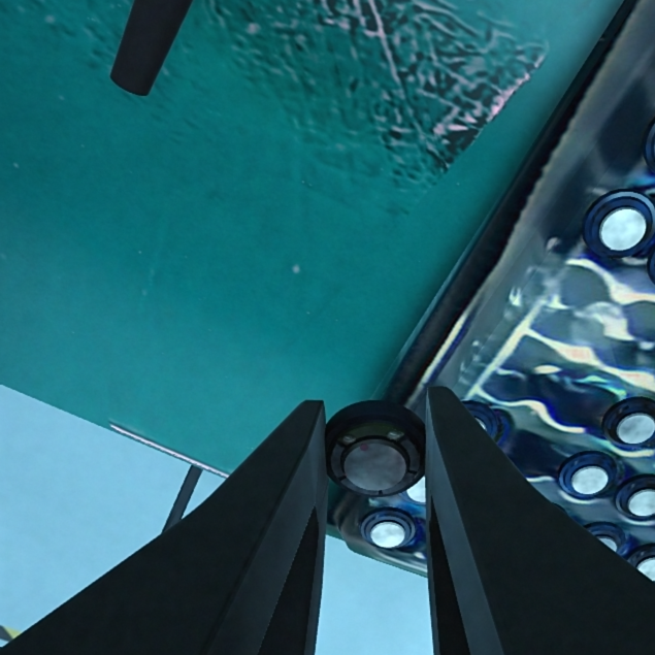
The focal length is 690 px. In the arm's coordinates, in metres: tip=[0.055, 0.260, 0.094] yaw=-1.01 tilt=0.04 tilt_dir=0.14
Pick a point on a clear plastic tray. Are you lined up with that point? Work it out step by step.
Clear plastic tray: pixel (572, 306)
Spot straight below the gripper: (378, 225)
Error right in the picture ≈ 0.045 m
Error up in the picture ≈ -0.015 m
Picture right, in the arm's axes = (cos(yaw), sin(yaw)) = (cos(-1.01), sin(-1.01)) = (0.532, -0.847)
Picture up, in the arm's axes = (-sin(yaw), cos(yaw)) = (0.847, 0.532)
Move = error right · picture right + error up · picture up = 0.045 · (0.532, -0.847) + (-0.015) · (0.847, 0.532) = (0.011, -0.046) m
Goal = tip + move = (0.055, 0.260) + (0.011, -0.046) = (0.066, 0.214) m
Distance to move = √(0.011² + (-0.046)²) = 0.047 m
Lined up (within 0.02 m)? 0.047 ≥ 0.02, so no
